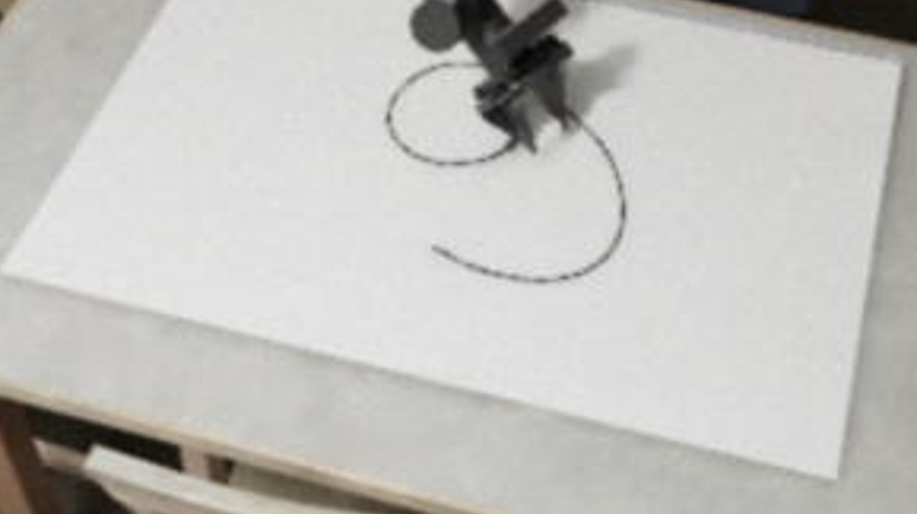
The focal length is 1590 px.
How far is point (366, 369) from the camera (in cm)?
161.0
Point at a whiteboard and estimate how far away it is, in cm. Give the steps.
Location: (242, 131)
Opposite edges: (118, 82), (869, 268)
Size in the image = sqrt((869 - 118)^2 + (268 - 82)^2) = 774 px
Actual size: about 88.7 cm
Distance from the camera = focal length * actual size / size in the image = 1590 * 88.7 / 774 = 182.2 cm
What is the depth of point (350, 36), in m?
1.924
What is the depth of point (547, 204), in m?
1.756
